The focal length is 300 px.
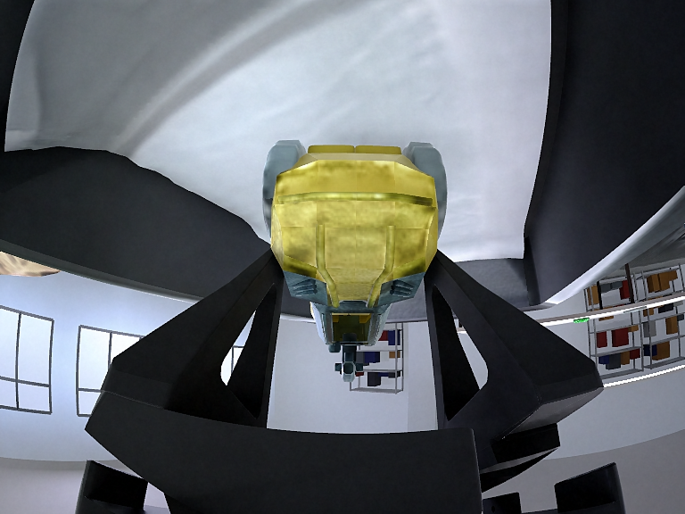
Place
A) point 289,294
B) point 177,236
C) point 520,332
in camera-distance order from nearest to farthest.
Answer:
point 520,332, point 177,236, point 289,294

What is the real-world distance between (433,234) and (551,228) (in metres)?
0.177

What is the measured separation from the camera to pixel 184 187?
211 millimetres

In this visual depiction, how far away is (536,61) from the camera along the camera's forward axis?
0.094 metres

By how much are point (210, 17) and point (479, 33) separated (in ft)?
0.357

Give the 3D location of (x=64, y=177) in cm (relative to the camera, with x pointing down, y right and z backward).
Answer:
(-4.9, -17.1, -12.0)

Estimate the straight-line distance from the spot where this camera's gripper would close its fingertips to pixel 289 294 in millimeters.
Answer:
224

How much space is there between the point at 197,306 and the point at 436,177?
83mm

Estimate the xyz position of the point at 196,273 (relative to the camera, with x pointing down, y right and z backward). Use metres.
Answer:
(0.013, -0.117, -0.219)

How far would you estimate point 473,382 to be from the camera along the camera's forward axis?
0.090 m

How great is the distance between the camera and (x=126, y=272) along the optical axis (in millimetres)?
162

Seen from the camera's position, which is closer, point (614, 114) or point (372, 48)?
point (614, 114)

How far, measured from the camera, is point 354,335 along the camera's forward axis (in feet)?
0.590

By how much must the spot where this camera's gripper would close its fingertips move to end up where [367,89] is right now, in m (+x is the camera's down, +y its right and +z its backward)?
(-0.081, 0.007, -0.011)

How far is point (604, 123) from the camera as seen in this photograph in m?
0.079

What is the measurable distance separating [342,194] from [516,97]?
11.4 centimetres

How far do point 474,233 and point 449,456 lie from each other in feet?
0.971

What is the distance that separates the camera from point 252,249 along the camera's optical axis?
281 millimetres

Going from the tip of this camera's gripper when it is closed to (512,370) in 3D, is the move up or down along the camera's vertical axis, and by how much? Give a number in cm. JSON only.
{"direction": "down", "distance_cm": 2.2}

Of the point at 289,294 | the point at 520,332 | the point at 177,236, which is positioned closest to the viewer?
the point at 520,332

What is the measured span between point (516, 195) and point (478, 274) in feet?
0.463

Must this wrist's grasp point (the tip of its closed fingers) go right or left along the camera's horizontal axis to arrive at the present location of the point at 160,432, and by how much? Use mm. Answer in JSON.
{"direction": "left", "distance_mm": 35}

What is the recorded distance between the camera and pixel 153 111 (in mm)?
129

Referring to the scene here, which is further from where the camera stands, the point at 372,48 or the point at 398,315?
the point at 398,315

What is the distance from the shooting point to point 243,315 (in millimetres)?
75

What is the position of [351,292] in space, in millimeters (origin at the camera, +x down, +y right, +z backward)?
(13, 3, -107)

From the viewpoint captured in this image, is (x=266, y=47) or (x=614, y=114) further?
(x=266, y=47)
